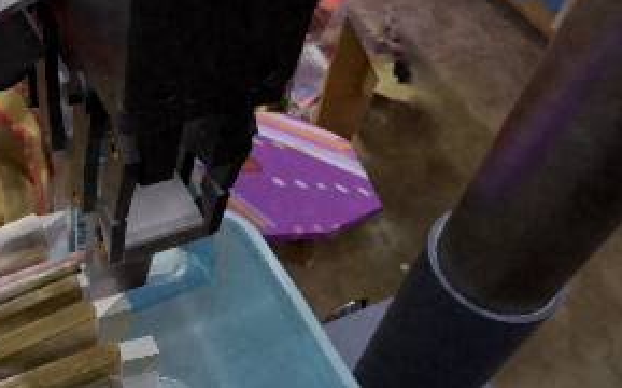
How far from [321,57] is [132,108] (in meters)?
1.44

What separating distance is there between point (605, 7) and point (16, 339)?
44.7 centimetres

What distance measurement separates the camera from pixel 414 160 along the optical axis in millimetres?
2080

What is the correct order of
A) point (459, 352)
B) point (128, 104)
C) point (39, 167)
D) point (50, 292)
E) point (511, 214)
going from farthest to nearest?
point (459, 352), point (511, 214), point (39, 167), point (50, 292), point (128, 104)

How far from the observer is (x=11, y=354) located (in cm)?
20.8

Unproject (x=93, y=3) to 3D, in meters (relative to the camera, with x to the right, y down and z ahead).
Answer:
(-0.041, -0.036, 0.126)

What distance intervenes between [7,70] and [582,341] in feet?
6.00

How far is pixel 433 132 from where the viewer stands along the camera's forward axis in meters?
2.18

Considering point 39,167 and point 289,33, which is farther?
point 39,167

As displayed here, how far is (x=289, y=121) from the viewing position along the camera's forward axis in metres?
0.74

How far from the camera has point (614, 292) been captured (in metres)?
1.89

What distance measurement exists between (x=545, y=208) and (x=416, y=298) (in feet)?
0.72

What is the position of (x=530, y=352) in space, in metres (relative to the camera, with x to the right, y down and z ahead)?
(0.548, 0.400, 1.708)

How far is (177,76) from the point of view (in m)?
0.13

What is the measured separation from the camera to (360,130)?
2123 millimetres

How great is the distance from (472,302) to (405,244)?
45.34 inches

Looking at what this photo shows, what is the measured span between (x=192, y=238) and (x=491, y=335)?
59.0cm

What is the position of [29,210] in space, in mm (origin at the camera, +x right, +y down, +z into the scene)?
(-165, 9, 377)

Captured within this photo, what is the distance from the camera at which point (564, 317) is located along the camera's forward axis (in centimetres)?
180.0

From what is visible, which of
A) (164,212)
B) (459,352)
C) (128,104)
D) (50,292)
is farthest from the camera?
(459,352)

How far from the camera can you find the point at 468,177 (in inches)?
81.71

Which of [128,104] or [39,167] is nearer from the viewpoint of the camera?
[128,104]
